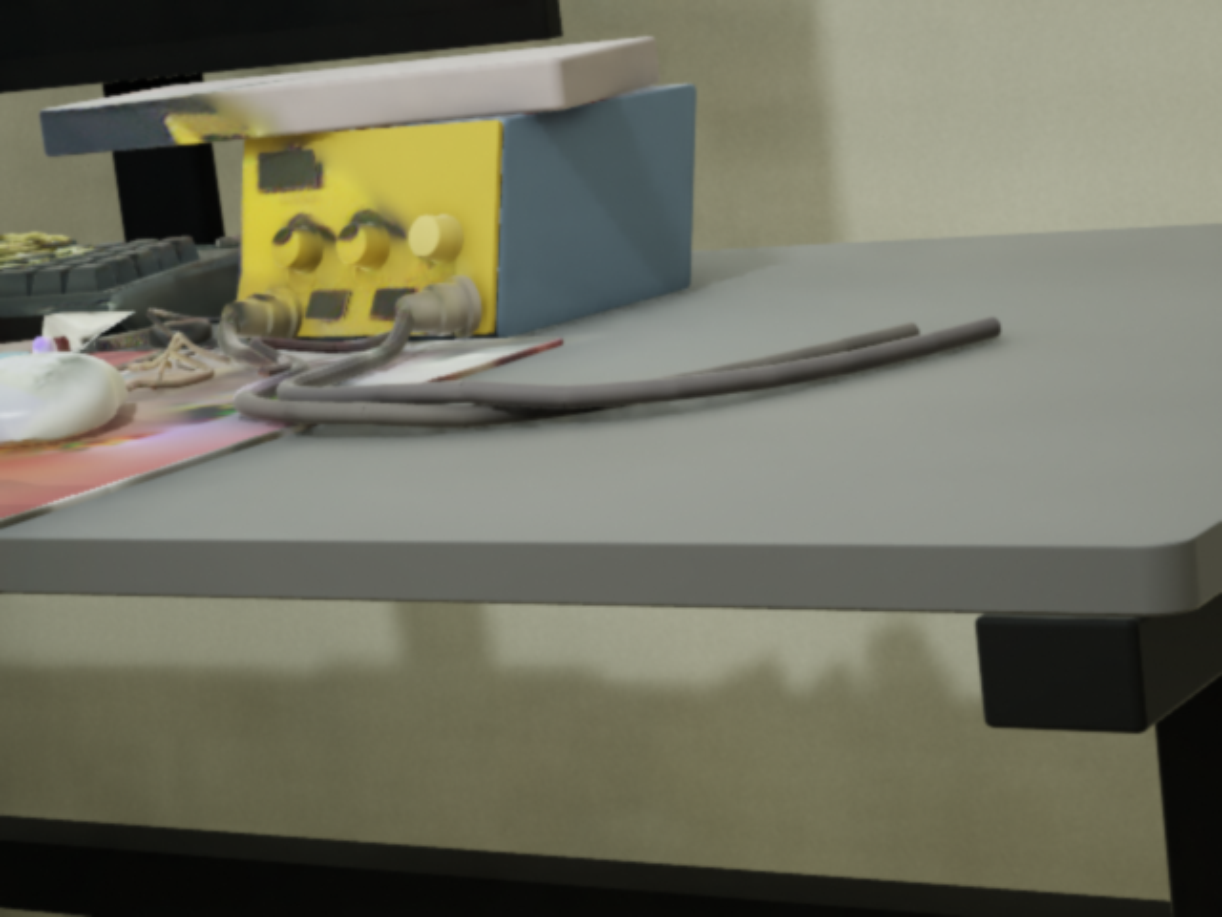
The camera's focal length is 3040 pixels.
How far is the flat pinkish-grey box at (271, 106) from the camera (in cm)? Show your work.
Physical size ≈ 28.0 cm
Endpoints: (42, 130), (658, 67)
Apparent size = √((658 - 42)² + (130 - 67)²) = 619 px
Distance from the camera = focal length × physical size / apparent size = 3040 × 28.0 / 619 = 137.5 cm
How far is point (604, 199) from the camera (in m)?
1.32
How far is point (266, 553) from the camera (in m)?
0.89
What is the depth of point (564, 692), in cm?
200.1
